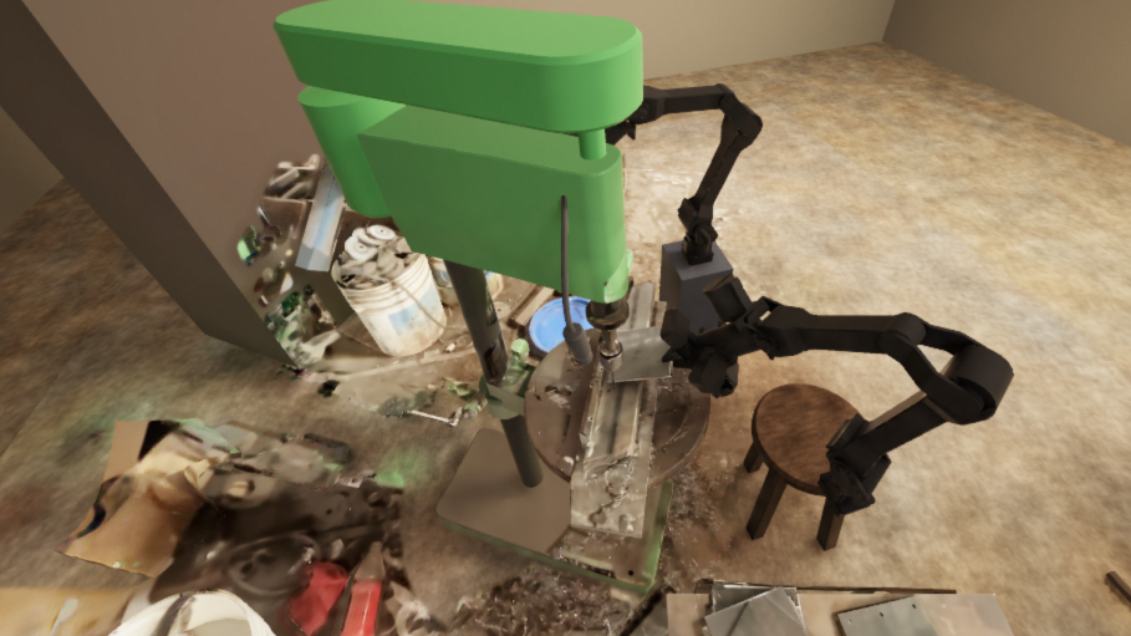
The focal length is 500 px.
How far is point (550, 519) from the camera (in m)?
1.325
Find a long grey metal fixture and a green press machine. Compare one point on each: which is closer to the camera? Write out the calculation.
Long grey metal fixture: at (599, 509), depth ≈ 79.6 cm
Green press machine: at (454, 71), depth ≈ 53.2 cm
Depths: 53.2 < 79.6
Answer: green press machine
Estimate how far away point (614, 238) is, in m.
0.646
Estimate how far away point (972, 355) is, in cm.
56.6
